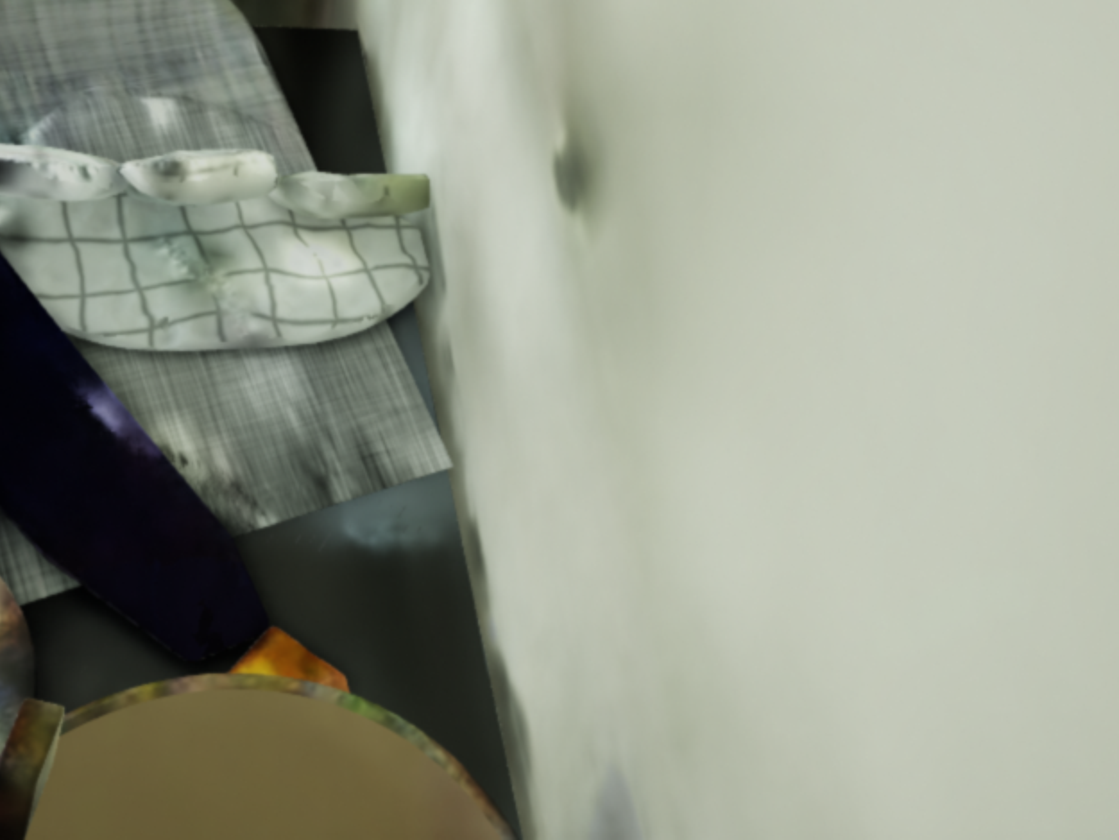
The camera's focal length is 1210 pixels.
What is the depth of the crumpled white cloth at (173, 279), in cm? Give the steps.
Actual size ~ 12.7 cm
Opposite edges: (172, 350), (177, 150)
Size in the image = sqrt((177 - 172)**2 + (350 - 150)**2) = 200 px
Distance = focal length * actual size / size in the image = 1210 * 12.7 / 200 = 76.8 cm
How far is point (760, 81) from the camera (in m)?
0.434
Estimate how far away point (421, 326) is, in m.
0.879
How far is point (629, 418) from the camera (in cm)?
55.1
